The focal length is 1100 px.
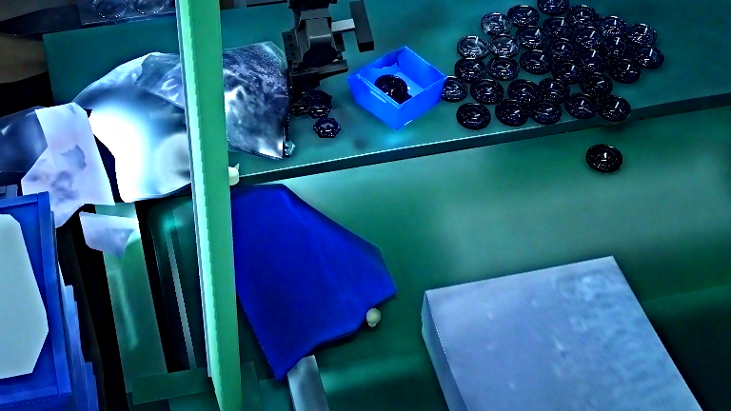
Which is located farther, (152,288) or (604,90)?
(604,90)

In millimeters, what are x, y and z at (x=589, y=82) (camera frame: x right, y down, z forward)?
(416, -229, 2046)

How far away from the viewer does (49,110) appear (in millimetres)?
1791

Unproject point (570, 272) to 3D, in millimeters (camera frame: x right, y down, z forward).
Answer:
(312, 102, 1678)

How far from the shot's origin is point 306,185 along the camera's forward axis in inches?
74.74

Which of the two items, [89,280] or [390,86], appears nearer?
[390,86]

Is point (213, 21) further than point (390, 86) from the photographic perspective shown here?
No

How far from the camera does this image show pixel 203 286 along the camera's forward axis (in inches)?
57.07

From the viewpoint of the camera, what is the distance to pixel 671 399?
1537 millimetres

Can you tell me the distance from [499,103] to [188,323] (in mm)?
701

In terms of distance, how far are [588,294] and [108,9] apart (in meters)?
1.129

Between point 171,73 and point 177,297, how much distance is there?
0.410m

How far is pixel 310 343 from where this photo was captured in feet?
5.472

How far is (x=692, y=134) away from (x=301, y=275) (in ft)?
2.607

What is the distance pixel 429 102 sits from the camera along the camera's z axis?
1978 millimetres

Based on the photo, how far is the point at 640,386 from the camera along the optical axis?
1549 mm

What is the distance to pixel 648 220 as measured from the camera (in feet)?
6.207
